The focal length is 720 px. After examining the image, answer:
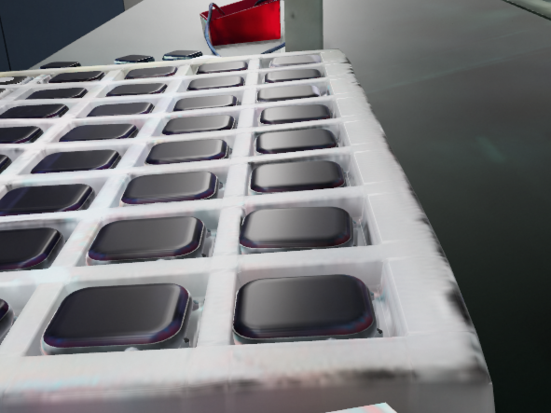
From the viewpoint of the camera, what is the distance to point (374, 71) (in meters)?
0.795

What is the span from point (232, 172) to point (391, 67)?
0.509 m

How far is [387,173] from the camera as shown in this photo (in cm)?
32.0

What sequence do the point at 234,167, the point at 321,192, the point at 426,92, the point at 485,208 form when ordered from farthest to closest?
1. the point at 426,92
2. the point at 485,208
3. the point at 234,167
4. the point at 321,192

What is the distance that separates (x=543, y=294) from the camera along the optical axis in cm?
33.1

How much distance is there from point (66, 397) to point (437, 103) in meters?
0.528

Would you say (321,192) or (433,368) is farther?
(321,192)

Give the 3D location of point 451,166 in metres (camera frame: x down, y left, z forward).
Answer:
(-0.028, -0.122, 0.497)

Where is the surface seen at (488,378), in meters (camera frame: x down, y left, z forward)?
(0.045, -0.056, 0.189)

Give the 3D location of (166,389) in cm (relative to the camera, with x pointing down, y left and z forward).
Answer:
(4.8, 2.9, 19.0)

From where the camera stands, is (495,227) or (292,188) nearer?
(292,188)

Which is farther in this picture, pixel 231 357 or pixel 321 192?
pixel 321 192

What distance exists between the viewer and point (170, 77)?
57.5cm

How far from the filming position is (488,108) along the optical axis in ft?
2.057

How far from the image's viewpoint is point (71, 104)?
51.8cm

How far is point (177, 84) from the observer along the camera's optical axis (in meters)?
0.550

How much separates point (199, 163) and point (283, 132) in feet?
0.190

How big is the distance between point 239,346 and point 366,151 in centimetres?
17.0

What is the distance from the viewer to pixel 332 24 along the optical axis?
44.47 inches

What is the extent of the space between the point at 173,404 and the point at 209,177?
0.164m

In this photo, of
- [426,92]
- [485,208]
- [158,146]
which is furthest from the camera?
[426,92]

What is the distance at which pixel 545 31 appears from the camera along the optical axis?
37.89 inches

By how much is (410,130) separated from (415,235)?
0.334 m
